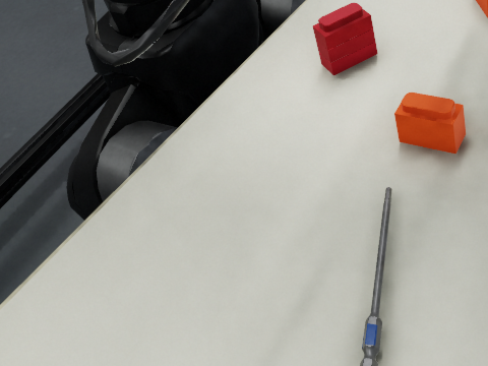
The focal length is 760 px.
> Say which is more distant from the camera: the dark red block at 347,41 or the small orange block at 430,123.
dark red block
> I'm curious how wide the dark red block at 347,41 is. Report lengths in centimeters.
3.6
> The small orange block at 430,123 less wide than 7.3 centimetres?
Yes
> Estimate the true distance between the dark red block at 347,41 and the small orange block at 430,123. Report lengths in centimeters.
8.9
